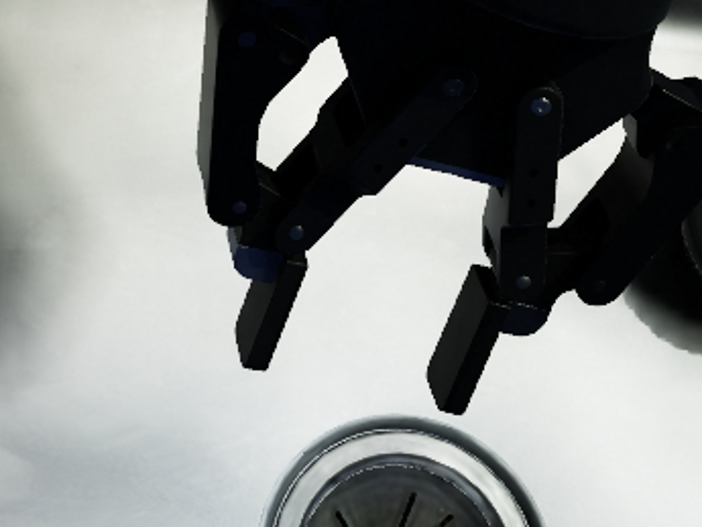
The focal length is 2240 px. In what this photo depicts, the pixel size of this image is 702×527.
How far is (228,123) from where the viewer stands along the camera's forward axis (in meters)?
0.553

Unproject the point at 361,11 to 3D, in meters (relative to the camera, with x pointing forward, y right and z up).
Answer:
(0.546, 0.002, 0.061)

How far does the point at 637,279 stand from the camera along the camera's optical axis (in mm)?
971

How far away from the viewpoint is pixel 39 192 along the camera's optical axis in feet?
2.931

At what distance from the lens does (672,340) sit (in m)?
0.968

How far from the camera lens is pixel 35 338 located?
0.877m

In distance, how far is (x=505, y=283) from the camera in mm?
596

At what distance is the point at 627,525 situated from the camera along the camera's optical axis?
93.9cm

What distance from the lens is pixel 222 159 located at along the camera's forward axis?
0.559 meters

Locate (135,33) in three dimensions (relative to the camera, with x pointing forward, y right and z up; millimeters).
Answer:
(925, -89, 95)

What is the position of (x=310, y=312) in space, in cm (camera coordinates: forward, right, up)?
(92.0, -1.7, -2.0)

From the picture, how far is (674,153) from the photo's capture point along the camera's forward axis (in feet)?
1.904
